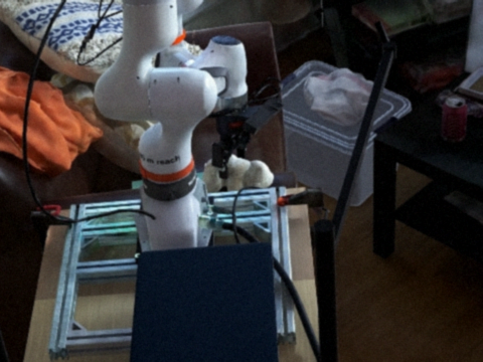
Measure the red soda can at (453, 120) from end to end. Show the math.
Actual size: about 12.9 cm
Endpoints: (452, 142), (455, 96)
Size in the image = sqrt((455 - 452)^2 + (142 - 96)^2) = 46 px
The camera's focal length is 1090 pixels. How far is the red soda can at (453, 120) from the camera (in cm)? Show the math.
Depth = focal length * actual size / size in the image = 1090 * 12.9 / 46 = 305.7 cm
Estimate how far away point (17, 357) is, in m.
3.027
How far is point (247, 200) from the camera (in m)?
2.473
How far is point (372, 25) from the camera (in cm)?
379.5
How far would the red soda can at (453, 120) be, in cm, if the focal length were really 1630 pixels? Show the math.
Depth = focal length * actual size / size in the image = 1630 * 12.9 / 46 = 457.1 cm
